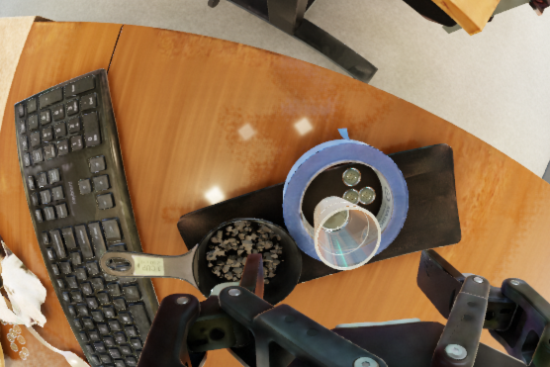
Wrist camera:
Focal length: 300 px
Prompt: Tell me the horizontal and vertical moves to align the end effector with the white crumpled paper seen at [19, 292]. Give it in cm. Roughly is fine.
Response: The end effector points straight at the white crumpled paper seen at [19, 292] after shifting 38 centimeters to the left and 10 centimeters down.

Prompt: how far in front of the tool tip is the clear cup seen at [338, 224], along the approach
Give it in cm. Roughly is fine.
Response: Ignoring sideways offset, the clear cup seen at [338, 224] is ahead of the fingertips along the gripper's axis by 11 centimeters.

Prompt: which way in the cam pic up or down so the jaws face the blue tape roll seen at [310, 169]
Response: To point right at the blue tape roll seen at [310, 169], the image-frame shift for the gripper is up.

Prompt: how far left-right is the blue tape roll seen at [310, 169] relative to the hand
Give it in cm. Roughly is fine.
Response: Lining my fingers up with the blue tape roll seen at [310, 169] takes a sideways move of 1 centimeter to the left.

